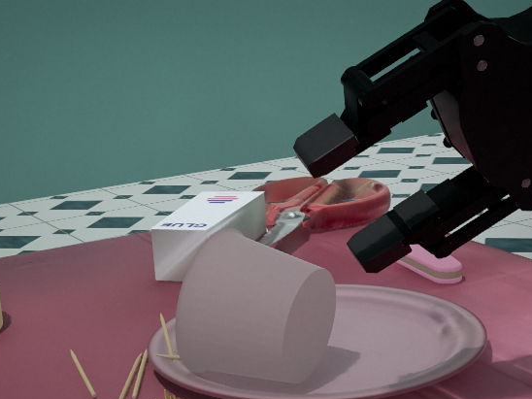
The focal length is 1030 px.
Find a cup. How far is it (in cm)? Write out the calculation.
Position in the image: (263, 304)
Opposite edges: (245, 375), (266, 245)
Size in pixels = sqrt((266 - 245)**2 + (375 - 245)**2) = 132 px
Real size ~ 5.6 cm
Depth = focal length * real size / size in pixels = 1030 * 5.6 / 132 = 43.7 cm
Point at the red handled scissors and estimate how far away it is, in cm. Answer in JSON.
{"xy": [296, 210], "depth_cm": 70.5}
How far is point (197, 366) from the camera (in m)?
0.448
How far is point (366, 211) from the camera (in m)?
0.714
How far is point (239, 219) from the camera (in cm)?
64.4
